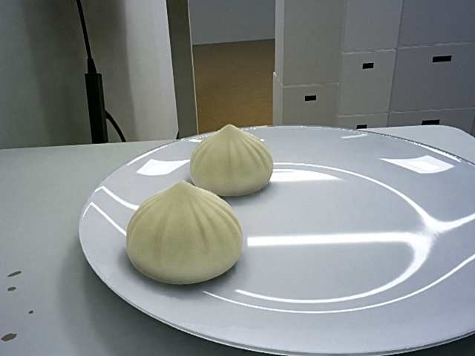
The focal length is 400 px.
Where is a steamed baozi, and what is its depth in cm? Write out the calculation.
Pixel: (185, 219)
Edge pixels: (131, 262), (233, 211)
Size in the image = √((233 − 131)² + (262 − 211)²) = 114 px
True size ≈ 7.2 cm
Distance = focal length × true size ÷ size in the image = 400 × 7.2 ÷ 114 = 25.3 cm
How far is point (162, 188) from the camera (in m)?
0.370
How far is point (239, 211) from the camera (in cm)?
32.7
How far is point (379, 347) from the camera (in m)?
0.173
